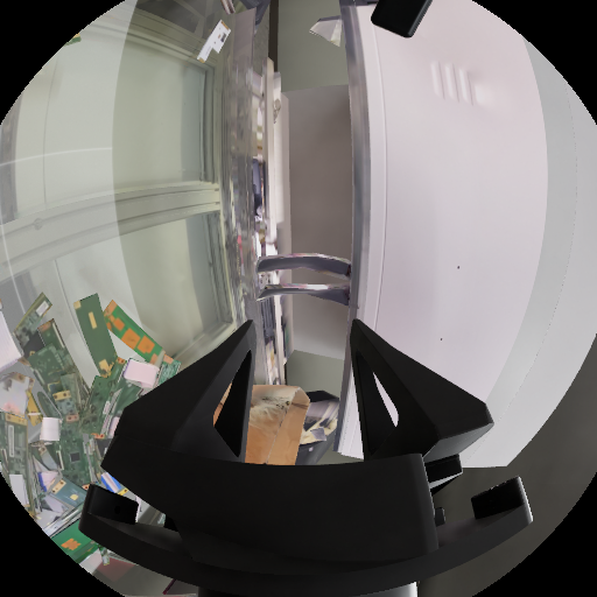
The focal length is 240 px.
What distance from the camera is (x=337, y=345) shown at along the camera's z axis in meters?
1.129

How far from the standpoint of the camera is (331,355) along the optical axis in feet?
3.821

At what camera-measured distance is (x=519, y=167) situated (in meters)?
0.228

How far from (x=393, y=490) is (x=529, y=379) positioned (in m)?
0.626

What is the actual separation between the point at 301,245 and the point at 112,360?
0.852 m

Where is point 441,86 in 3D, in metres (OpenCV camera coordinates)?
(0.232, -0.344, 0.226)

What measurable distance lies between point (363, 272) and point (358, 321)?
332 mm

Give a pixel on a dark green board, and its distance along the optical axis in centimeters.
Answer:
(104,363), 22.7 centimeters

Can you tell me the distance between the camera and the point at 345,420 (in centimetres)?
59.0

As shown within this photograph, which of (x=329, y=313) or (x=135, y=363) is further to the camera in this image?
(x=329, y=313)

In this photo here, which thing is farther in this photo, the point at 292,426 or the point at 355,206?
the point at 292,426

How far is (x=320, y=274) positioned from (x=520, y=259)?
31.04 inches

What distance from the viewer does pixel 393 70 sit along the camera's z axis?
9.50 inches

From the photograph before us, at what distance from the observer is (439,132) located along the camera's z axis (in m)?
0.266

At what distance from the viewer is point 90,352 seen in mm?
207

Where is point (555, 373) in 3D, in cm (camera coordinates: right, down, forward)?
(61.6, 18.0, 30.6)

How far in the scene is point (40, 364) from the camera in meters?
0.139

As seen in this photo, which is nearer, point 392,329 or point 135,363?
point 135,363
